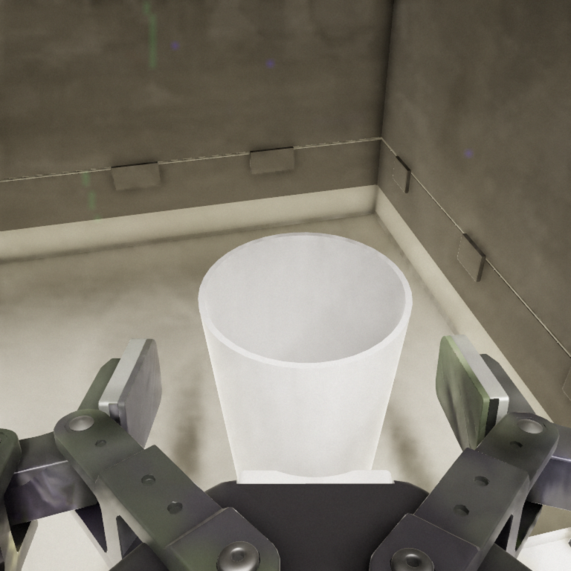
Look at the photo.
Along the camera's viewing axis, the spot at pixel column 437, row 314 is 33.6 centimetres out.
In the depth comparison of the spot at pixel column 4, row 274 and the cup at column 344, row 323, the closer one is the cup at column 344, row 323.
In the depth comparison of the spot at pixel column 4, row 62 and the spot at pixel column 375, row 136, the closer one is the spot at pixel column 4, row 62.
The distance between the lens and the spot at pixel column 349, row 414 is 16.7 centimetres.
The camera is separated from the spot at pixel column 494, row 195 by 26.3 centimetres.
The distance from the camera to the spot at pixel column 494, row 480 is 10.4 centimetres.
